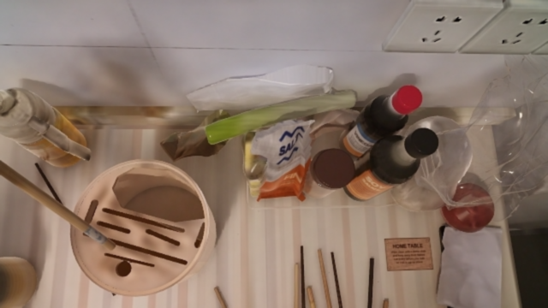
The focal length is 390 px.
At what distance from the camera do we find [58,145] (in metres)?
0.504

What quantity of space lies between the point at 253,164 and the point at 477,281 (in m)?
0.422

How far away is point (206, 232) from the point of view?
0.441m

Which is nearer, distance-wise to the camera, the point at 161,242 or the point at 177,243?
the point at 161,242

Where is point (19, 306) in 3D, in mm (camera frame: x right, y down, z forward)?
(-370, 222, 567)

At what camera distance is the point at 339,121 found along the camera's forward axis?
622 millimetres

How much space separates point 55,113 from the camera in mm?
548

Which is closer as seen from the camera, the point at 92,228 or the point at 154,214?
the point at 92,228

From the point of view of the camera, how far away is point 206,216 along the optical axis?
17.54 inches

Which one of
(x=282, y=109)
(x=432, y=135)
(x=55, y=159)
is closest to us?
(x=432, y=135)

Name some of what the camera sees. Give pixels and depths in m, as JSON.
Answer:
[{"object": "cream utensil holder", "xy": [149, 206], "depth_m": 0.598}, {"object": "bamboo chopstick", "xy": [61, 210], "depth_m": 0.298}, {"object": "spice jar brown lid", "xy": [330, 178], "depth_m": 0.542}]

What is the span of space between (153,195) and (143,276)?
19.6 cm

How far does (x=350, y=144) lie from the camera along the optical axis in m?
0.628

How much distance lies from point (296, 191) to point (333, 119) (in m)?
0.129

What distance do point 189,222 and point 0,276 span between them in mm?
278

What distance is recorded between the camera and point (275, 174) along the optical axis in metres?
0.547

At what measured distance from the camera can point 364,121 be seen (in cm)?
55.1

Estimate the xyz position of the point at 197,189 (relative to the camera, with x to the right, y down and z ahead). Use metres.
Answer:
(-0.089, 0.041, 0.452)
